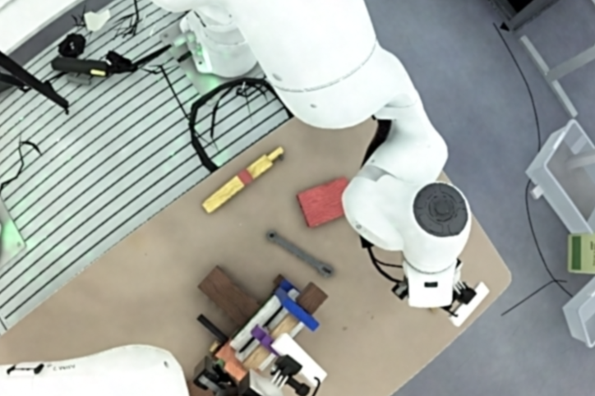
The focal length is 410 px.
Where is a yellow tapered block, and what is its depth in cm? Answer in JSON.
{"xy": [221, 197], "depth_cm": 78.2}
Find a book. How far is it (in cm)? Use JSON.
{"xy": [329, 208], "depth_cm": 80.7}
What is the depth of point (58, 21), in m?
1.679
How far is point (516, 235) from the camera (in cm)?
186.7
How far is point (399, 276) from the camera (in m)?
0.826
